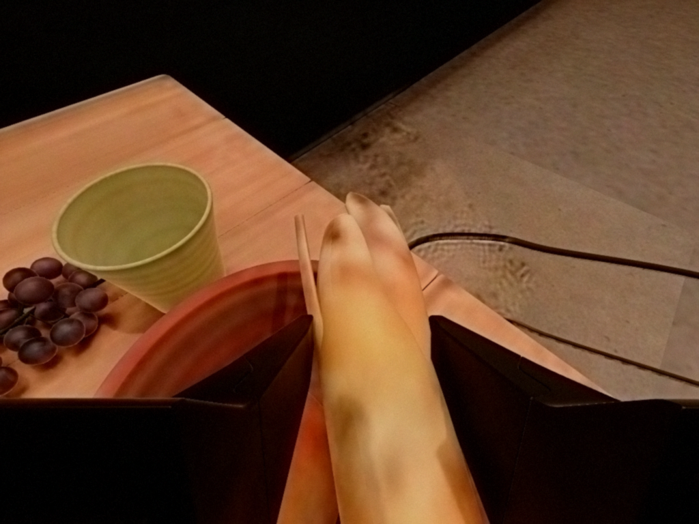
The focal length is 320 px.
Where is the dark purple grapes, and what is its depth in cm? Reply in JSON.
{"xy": [24, 294], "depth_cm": 18.3}
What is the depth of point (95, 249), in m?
0.187
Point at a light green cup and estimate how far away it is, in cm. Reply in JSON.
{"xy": [166, 239], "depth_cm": 23.1}
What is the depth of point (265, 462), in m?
0.061
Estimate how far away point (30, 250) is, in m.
0.254
